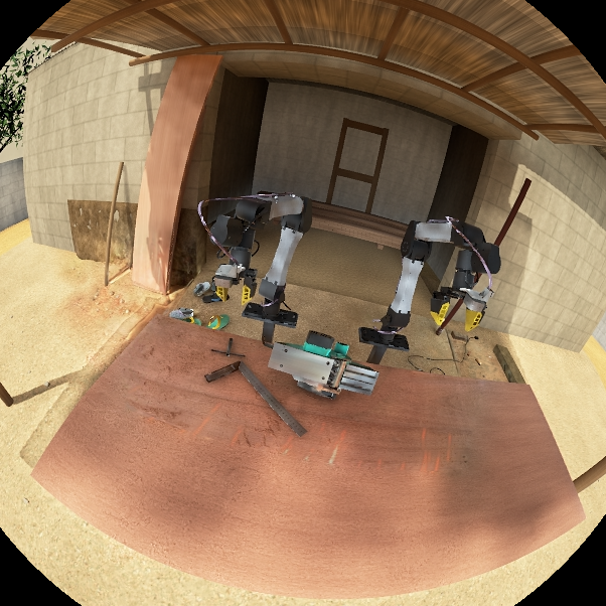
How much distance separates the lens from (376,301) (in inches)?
91.50

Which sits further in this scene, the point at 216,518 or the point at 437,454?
the point at 437,454

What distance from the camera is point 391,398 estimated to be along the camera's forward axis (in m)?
0.75

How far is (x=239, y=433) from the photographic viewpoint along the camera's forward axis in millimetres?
563

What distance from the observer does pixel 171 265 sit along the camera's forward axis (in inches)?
78.92

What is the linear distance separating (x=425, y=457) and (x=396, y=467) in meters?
0.10

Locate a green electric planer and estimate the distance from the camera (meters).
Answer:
(310, 360), 0.689 meters

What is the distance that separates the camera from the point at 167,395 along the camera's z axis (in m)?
0.60

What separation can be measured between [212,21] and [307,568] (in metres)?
2.30

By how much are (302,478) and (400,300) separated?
64.6 centimetres

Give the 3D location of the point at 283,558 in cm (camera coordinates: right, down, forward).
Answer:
(-3.4, 48.7, 32.1)

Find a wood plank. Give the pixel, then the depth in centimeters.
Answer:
(189,71), 123.2 centimeters

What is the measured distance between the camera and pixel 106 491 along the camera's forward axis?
0.33 meters

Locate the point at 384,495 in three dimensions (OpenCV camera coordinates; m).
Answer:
(0.192, 0.452, 0.469)

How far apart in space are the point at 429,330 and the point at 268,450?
1.98 meters

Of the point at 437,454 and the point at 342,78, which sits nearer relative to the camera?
the point at 437,454

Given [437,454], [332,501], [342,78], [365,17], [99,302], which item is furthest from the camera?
[99,302]

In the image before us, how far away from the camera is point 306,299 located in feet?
6.99

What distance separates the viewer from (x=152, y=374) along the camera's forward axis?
64.0 cm
